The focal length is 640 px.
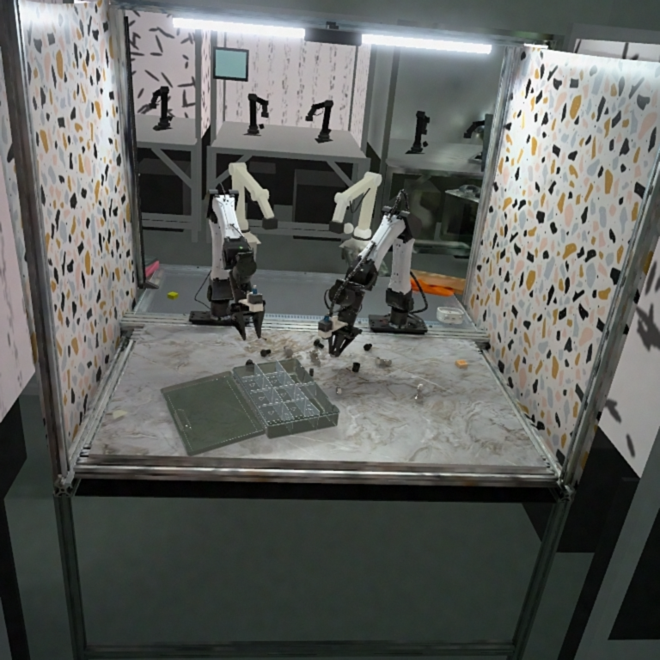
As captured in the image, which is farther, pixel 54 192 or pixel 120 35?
pixel 120 35

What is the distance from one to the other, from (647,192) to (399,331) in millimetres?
1041

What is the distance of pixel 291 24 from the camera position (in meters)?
2.009

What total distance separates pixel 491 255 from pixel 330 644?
136.0 centimetres

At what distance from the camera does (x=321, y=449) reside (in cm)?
156.5

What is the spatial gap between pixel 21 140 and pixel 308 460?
90.1cm

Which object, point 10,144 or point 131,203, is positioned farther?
point 131,203

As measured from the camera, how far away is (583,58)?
1.694 m

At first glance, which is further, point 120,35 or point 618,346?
point 120,35

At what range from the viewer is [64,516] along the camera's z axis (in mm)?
1492

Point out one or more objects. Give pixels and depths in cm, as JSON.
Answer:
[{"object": "grey compartment container", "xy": [263, 398], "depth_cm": 169.6}]

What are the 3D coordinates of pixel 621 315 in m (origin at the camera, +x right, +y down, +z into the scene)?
(0.628, -0.031, 1.384)

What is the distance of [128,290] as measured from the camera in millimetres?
2215

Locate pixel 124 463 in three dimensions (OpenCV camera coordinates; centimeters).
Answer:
(-47.2, 30.7, 147.5)

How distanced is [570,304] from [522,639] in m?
0.953

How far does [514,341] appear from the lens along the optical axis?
2.019m

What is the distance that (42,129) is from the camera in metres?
1.389

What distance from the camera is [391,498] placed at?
153.6 cm
